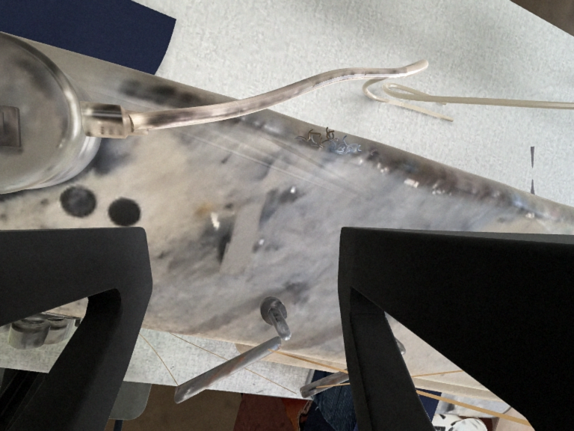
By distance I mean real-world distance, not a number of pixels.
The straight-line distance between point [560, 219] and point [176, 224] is 19 centimeters.
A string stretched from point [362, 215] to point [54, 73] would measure 12 centimeters.
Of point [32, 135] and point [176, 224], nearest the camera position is point [32, 135].
